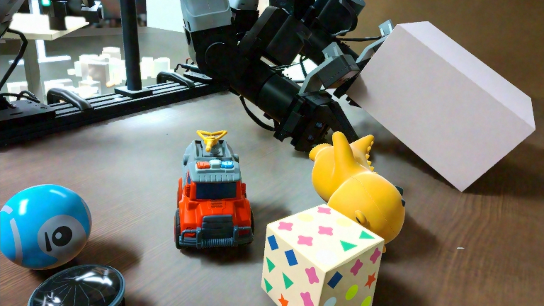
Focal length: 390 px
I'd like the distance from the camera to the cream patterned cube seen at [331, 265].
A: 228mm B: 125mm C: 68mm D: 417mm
A
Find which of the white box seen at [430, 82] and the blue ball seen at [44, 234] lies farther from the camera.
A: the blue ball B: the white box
B
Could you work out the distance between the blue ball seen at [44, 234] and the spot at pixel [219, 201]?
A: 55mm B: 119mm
B
